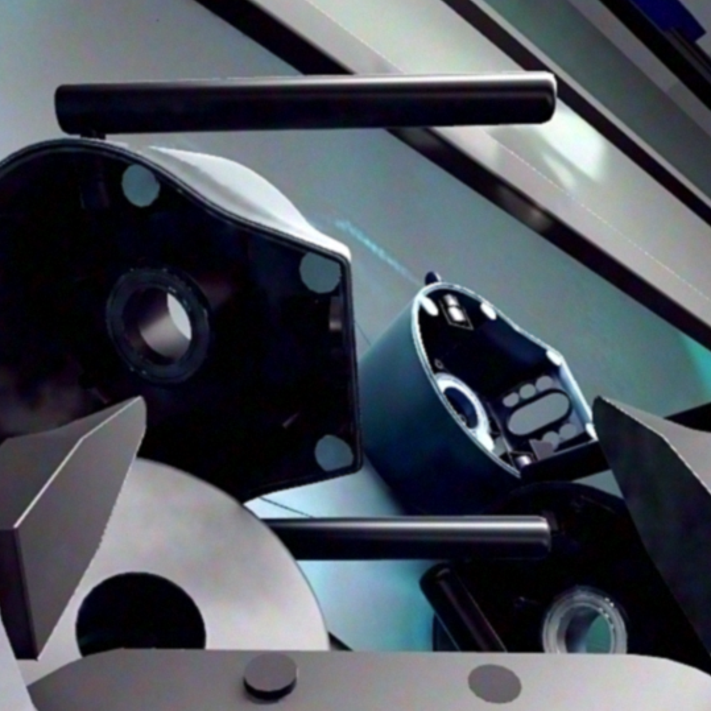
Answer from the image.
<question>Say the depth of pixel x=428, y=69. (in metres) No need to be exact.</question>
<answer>0.84 metres</answer>
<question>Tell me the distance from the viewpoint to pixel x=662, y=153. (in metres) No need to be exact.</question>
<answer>1.55 metres</answer>
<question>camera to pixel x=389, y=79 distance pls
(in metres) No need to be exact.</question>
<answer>0.21 metres</answer>
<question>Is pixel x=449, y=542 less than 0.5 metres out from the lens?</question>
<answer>Yes</answer>
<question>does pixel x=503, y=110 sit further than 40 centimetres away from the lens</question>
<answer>No</answer>
